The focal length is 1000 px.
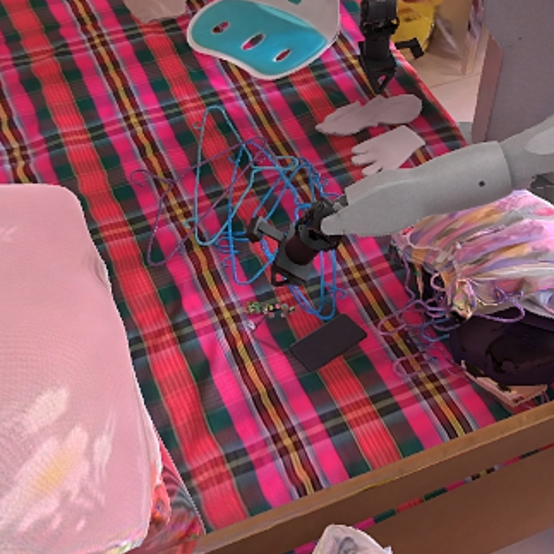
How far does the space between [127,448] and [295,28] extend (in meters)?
1.479

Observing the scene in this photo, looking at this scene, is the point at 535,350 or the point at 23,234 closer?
the point at 23,234

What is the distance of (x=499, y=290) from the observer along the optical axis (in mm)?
1818

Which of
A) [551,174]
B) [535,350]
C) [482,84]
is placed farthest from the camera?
[482,84]

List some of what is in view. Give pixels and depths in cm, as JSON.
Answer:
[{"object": "black phone", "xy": [323, 343], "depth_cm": 193.2}]

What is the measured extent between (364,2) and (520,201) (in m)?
0.533

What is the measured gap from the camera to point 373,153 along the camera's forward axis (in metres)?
2.271

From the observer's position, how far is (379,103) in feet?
7.801

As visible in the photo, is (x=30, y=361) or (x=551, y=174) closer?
(x=30, y=361)

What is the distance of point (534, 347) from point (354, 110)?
811 millimetres

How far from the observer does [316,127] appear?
2.326 metres

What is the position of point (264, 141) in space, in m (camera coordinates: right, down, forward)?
(-0.027, -0.308, 2.270)

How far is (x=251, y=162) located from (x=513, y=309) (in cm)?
69.8

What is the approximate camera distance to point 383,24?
2142mm

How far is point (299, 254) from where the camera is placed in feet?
5.908

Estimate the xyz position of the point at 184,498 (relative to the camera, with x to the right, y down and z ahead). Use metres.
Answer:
(-0.144, 0.343, 1.570)

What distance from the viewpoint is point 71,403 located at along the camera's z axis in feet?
4.325

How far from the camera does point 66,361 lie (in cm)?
133.6
